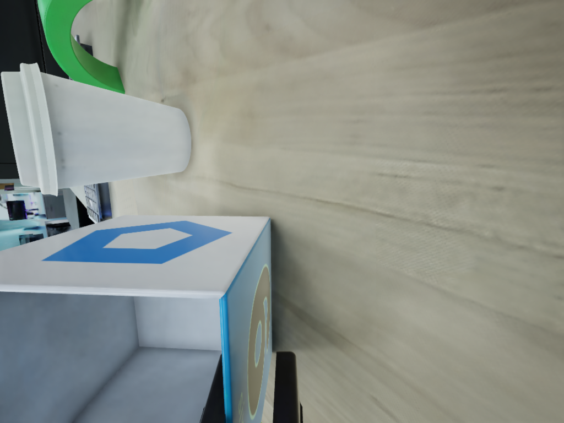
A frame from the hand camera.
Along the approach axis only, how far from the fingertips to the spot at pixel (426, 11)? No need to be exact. About 1 centimetre.
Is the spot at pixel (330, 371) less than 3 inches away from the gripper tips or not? Yes.
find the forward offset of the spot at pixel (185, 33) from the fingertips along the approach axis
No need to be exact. About 13 centimetres.
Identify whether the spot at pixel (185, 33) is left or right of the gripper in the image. Left.
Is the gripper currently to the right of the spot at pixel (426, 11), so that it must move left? No.
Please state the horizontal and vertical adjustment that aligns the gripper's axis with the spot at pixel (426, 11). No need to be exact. Shift 5 centimetres to the right and 13 centimetres up.
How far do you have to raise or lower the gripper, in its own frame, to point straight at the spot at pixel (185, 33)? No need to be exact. The up/down offset of the spot at pixel (185, 33) from the tool axis, in the gripper's own frame, is 17 centimetres up.
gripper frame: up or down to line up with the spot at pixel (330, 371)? To aim directly at the spot at pixel (330, 371), the end effector must shift, in its own frame, down.
